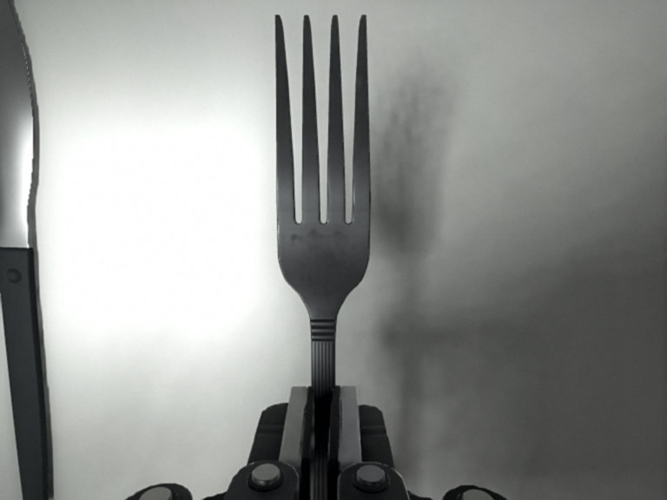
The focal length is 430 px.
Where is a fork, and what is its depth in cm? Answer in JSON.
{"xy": [317, 271], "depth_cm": 11.9}
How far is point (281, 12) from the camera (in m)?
0.157
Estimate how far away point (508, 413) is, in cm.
17.9
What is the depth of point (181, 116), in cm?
16.4
